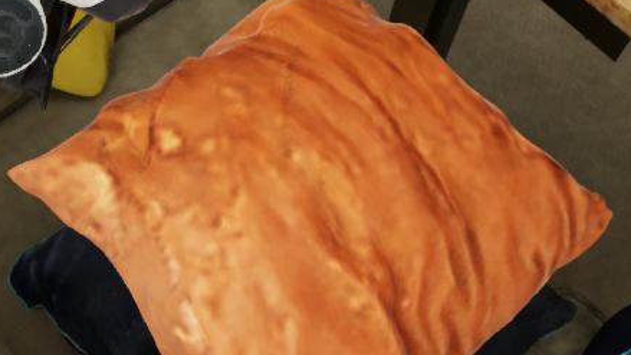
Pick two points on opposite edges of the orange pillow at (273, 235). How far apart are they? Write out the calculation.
Real span ≈ 37.1 cm
Opposite edges: (159, 350), (445, 62)
Span in pixels = sqrt((445 - 159)^2 + (350 - 62)^2) = 406 px
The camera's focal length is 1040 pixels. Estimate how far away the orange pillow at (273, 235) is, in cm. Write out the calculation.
Depth = focal length * real span / span in pixels = 1040 * 37.1 / 406 = 95.0 cm
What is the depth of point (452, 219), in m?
0.900
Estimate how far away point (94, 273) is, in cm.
105.1
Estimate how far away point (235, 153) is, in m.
0.888
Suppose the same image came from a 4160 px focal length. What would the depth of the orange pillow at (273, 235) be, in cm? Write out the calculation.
Depth = focal length * real span / span in pixels = 4160 * 37.1 / 406 = 380.1 cm
